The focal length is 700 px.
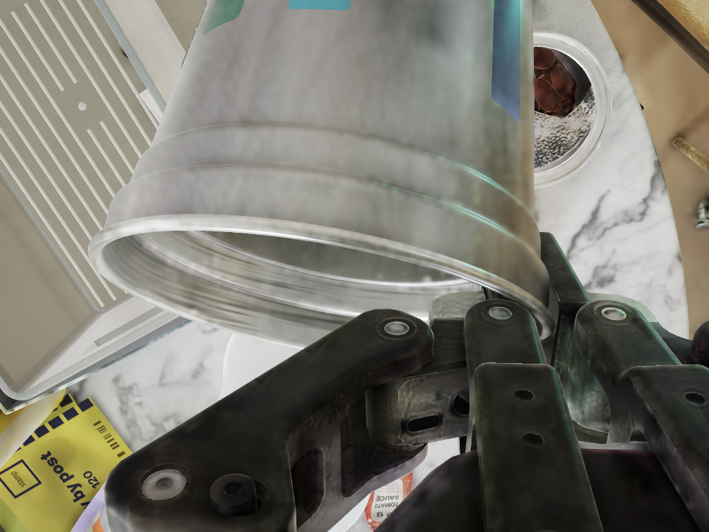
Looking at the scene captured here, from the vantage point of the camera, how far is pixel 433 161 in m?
0.12

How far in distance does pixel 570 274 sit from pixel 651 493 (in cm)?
6.1

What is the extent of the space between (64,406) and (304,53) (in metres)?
0.45

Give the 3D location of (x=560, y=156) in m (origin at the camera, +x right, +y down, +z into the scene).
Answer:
(0.116, -0.062, 0.397)

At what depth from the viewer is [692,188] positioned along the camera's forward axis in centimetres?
121.1

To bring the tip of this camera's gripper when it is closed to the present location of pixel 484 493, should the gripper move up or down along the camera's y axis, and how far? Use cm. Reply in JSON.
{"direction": "down", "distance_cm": 2.5}

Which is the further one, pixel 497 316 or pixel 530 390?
pixel 497 316

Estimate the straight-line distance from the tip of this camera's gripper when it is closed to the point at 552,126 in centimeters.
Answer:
27.8

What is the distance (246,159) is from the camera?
0.11 m

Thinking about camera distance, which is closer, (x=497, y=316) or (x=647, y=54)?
(x=497, y=316)

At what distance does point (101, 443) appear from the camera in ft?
1.65

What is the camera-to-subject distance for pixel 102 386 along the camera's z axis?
1.625ft

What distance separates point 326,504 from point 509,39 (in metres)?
0.09

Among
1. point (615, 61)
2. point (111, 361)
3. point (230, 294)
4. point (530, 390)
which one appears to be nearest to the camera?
point (530, 390)

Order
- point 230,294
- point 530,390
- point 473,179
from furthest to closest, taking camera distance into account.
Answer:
1. point 230,294
2. point 473,179
3. point 530,390

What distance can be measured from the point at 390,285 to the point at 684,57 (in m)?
1.15

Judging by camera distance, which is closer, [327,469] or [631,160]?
[327,469]

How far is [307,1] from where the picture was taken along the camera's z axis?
0.13 metres

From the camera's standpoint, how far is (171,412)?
50.0 centimetres

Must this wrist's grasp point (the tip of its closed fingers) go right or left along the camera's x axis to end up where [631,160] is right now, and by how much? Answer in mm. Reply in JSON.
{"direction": "right", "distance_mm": 143}

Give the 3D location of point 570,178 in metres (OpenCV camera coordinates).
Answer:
(0.141, -0.057, 0.459)

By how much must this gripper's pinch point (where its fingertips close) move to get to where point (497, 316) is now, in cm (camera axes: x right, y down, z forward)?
(-1.2, 0.8, -4.7)

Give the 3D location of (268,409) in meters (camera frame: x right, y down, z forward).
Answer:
(-0.012, 0.020, 0.097)

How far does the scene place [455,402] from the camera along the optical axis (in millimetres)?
120

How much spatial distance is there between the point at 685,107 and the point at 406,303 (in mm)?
1156

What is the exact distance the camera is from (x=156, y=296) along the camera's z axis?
0.553 feet

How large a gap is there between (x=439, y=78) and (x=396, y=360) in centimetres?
5.0
